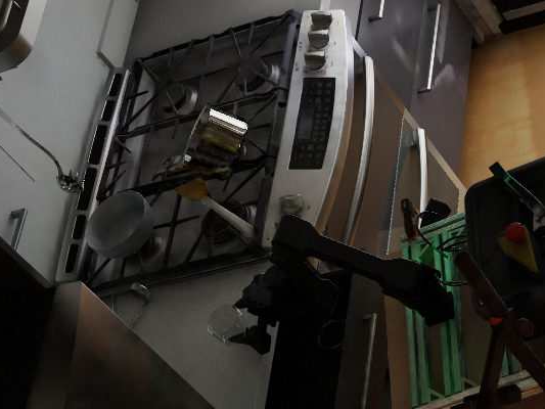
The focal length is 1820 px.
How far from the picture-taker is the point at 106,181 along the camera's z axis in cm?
466.8

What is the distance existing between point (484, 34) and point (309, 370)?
6.027ft

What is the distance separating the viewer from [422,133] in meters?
4.882

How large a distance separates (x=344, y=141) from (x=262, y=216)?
0.293 meters

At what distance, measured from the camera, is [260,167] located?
436.1cm

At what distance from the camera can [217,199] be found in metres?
4.493

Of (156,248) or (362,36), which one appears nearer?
(156,248)

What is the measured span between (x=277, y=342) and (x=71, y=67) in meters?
0.999

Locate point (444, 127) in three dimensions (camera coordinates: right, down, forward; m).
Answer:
(0.496, -0.223, 5.262)

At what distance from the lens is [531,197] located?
3.622 metres

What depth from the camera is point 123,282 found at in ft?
14.388

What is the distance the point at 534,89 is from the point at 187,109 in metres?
1.204

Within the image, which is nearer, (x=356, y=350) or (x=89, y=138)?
(x=356, y=350)

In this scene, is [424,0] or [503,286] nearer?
[503,286]

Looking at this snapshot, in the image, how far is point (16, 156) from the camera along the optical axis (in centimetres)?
396.5

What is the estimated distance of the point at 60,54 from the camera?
4765 millimetres

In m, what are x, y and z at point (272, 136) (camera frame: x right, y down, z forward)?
(0.000, -0.169, 4.528)
